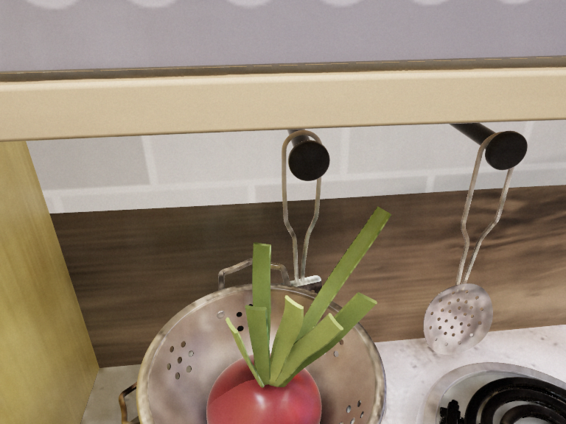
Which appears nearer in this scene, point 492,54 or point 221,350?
point 492,54

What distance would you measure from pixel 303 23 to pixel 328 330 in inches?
3.39

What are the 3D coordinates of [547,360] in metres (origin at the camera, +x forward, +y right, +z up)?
(0.321, 0.202, -0.113)

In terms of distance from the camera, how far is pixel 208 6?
72 millimetres

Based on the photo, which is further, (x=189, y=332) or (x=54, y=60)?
(x=189, y=332)

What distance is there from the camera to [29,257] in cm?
22.7

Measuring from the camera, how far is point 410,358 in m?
0.324

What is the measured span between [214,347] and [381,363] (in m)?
0.079

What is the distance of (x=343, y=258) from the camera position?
0.559 ft

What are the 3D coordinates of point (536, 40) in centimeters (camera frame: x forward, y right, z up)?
(8.1, 4.9, 3.3)

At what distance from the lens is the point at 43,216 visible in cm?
24.5

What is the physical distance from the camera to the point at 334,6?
0.243ft

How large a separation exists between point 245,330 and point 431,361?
0.182m

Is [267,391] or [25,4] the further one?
[267,391]

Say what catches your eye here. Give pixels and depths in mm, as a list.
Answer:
- silver perforated utensil (465, 337): 259 mm
- onion (244, 389): 170 mm
- slotted turner (314, 282): 251 mm

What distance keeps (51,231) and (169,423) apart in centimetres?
14.9

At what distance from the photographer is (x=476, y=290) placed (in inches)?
9.88

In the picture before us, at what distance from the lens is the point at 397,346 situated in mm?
335
